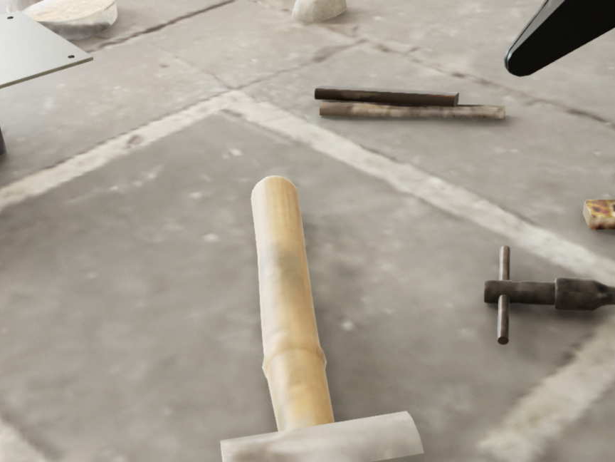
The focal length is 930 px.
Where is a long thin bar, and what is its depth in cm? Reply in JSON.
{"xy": [497, 109], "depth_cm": 64.0}
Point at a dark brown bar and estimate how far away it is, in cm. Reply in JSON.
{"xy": [353, 92], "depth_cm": 65.4}
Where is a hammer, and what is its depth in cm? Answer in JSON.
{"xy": [327, 455], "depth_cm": 35.6}
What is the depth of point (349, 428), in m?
0.366
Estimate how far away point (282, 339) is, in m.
0.417
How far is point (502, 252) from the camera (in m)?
0.501
